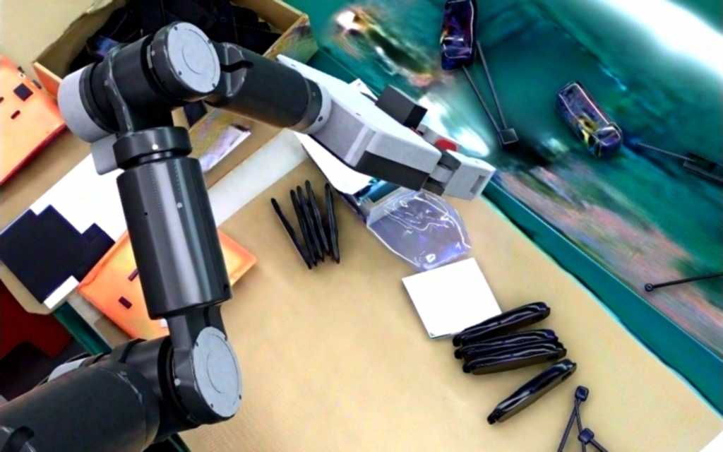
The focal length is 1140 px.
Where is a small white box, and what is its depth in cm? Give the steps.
Pixel: (435, 294)
Opposite edges: (417, 312), (485, 279)
Size in the image = sqrt((485 - 417)^2 + (312 - 279)^2) = 76 px
Physical size: about 8.2 cm
Distance from the camera = focal length * physical size / size in the image = 1140 * 8.2 / 76 = 123.0 cm
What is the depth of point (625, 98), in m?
1.34
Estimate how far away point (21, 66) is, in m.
1.47
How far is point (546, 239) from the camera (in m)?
1.26
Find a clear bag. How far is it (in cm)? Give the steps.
Pixel: (444, 238)
Opposite edges: (402, 195), (434, 268)
Size in the image = sqrt((434 - 402)^2 + (268 - 195)^2) = 80 px
Physical size: about 8.7 cm
Distance from the camera = focal length * physical size / size in the image = 1140 * 8.7 / 80 = 124.0 cm
